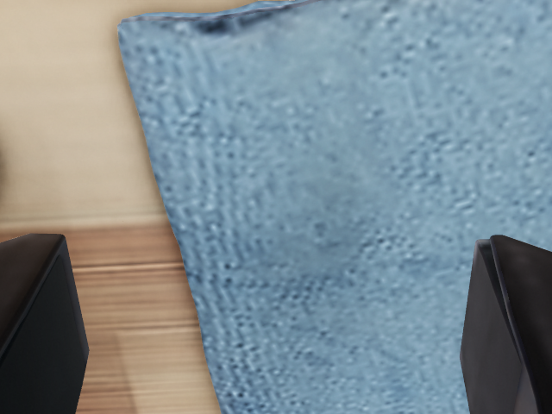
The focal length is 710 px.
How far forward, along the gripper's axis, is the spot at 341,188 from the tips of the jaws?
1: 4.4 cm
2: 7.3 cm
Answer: 1
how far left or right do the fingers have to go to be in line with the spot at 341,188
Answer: Right by 1.1 cm
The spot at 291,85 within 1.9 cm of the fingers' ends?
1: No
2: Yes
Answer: 1
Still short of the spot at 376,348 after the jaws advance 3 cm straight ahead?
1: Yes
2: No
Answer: 1
